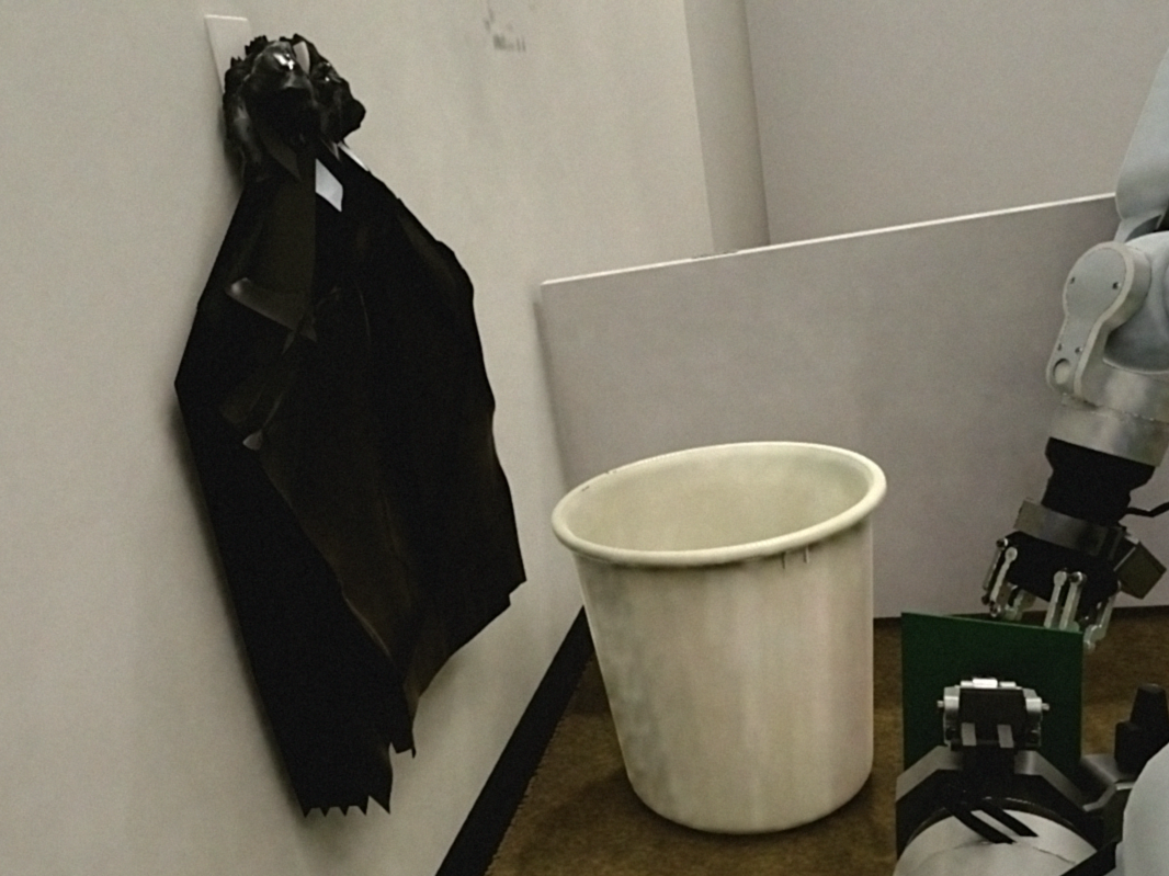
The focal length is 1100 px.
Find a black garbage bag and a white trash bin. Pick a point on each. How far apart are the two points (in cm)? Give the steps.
Black garbage bag: pixel (379, 443), depth ~ 65.5 cm
White trash bin: pixel (705, 535), depth ~ 101.4 cm
Gap across the image ~ 26.9 cm
Depth gap = 101.4 - 65.5 = 35.9 cm
Distance = sqrt(gap across the image**2 + depth gap**2) = sqrt(26.9**2 + 35.9**2) = 44.9 cm
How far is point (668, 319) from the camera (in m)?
1.107
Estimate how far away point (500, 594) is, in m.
0.809
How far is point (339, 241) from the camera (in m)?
0.613
